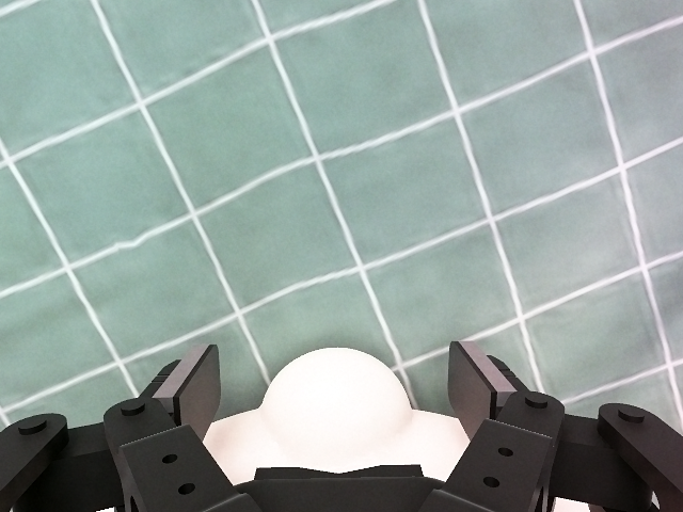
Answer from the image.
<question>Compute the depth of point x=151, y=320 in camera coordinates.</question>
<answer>15.6 cm</answer>
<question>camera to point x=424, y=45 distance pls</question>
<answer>14.1 cm</answer>
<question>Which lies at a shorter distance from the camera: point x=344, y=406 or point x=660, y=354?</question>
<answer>point x=344, y=406</answer>
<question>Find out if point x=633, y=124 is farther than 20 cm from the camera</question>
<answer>nope</answer>
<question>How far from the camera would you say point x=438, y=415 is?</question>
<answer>16.1 cm</answer>
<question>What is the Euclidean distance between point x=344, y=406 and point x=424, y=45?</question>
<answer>11.7 cm</answer>
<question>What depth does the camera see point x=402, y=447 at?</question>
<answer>13.9 cm</answer>
